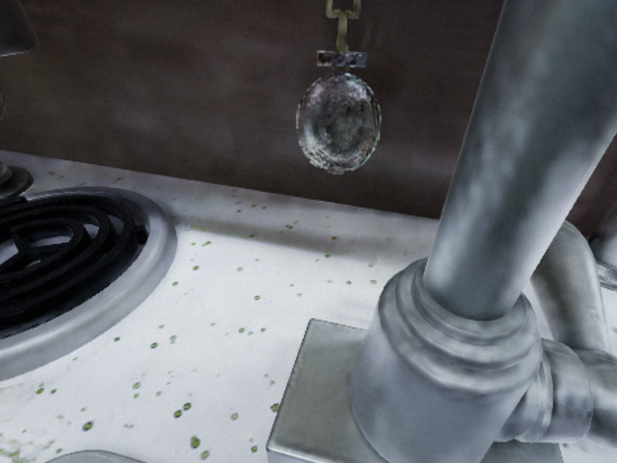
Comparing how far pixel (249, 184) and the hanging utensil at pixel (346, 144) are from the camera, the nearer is the hanging utensil at pixel (346, 144).
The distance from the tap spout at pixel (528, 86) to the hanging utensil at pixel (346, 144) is 10.8 cm.
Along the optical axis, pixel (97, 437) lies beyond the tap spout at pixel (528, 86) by 8.2 cm.
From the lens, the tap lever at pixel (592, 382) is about 7.3 cm away.
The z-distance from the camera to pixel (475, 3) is 13.7 cm.
